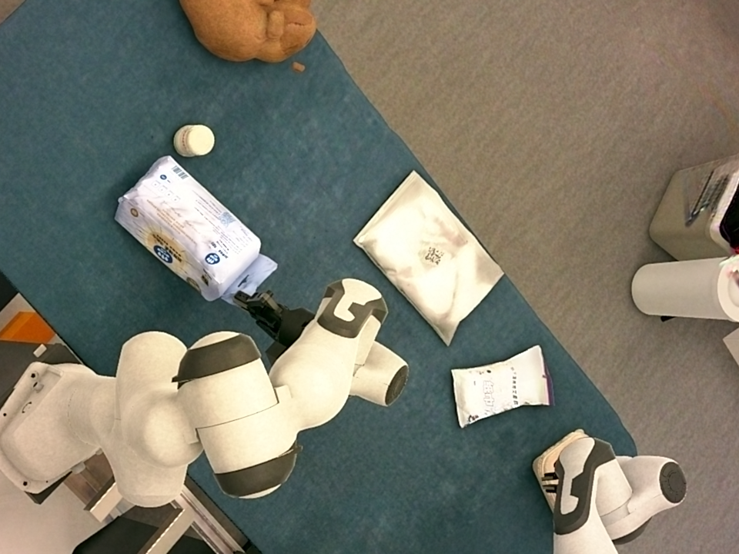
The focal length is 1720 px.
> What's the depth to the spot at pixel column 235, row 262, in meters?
~2.81m
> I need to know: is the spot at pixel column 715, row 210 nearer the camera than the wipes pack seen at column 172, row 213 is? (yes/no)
no
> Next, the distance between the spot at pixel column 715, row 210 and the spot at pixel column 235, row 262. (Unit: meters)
~1.79m
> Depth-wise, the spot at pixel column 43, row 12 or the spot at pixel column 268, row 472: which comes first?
the spot at pixel column 268, row 472
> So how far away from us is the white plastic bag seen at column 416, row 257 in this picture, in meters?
~3.15m
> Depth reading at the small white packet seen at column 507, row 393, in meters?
~3.27m
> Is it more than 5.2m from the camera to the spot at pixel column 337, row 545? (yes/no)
no
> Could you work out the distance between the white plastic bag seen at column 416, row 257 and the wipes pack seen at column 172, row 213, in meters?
~0.55m
